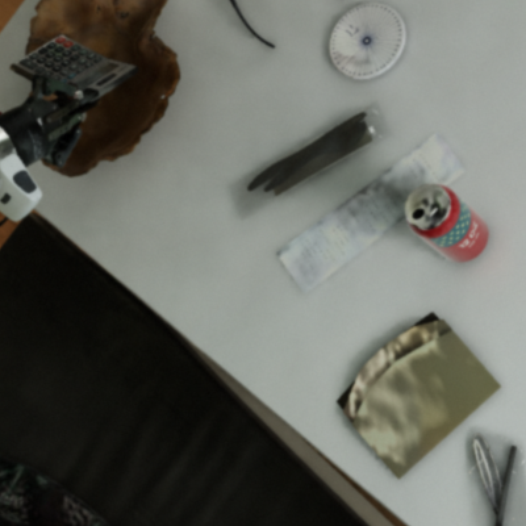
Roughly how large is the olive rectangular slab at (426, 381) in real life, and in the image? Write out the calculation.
Real size ≈ 16.4 cm
Edge pixels: (363, 437), (466, 346)
Apparent size = √((466 − 363)² + (437 − 346)²) = 137 px
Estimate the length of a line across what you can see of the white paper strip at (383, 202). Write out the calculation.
Real size ≈ 25.1 cm
Edge pixels: (290, 273), (452, 152)
Apparent size = √((452 − 290)² + (273 − 152)²) = 202 px
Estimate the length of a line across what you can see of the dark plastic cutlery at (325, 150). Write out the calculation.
Real size ≈ 22.6 cm
Edge pixels: (234, 203), (385, 117)
Apparent size = √((385 − 234)² + (203 − 117)²) = 174 px
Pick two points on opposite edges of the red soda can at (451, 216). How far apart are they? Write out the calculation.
Real size ≈ 6.4 cm
Edge pixels: (428, 243), (464, 201)
Apparent size = √((464 − 428)² + (243 − 201)²) = 55 px
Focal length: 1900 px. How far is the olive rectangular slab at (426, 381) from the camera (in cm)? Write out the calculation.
Distance from the camera = focal length × real size ÷ apparent size = 1900 × 16.4 ÷ 137 = 227.4 cm
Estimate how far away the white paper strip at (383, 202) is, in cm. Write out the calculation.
Distance from the camera = focal length × real size ÷ apparent size = 1900 × 25.1 ÷ 202 = 236.1 cm
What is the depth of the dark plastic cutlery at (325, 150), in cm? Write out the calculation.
Distance from the camera = focal length × real size ÷ apparent size = 1900 × 22.6 ÷ 174 = 246.8 cm
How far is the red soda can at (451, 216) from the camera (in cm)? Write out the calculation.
Distance from the camera = focal length × real size ÷ apparent size = 1900 × 6.4 ÷ 55 = 221.1 cm
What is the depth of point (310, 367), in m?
2.331
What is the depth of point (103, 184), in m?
2.586
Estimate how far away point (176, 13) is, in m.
2.621
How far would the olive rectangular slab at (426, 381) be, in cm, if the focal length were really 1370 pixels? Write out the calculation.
Distance from the camera = focal length × real size ÷ apparent size = 1370 × 16.4 ÷ 137 = 164.0 cm
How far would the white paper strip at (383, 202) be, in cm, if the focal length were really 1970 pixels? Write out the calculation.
Distance from the camera = focal length × real size ÷ apparent size = 1970 × 25.1 ÷ 202 = 244.8 cm
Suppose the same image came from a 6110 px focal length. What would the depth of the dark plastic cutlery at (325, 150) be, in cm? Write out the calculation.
Distance from the camera = focal length × real size ÷ apparent size = 6110 × 22.6 ÷ 174 = 793.6 cm
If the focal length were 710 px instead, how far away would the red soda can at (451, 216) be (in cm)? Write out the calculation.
Distance from the camera = focal length × real size ÷ apparent size = 710 × 6.4 ÷ 55 = 82.6 cm
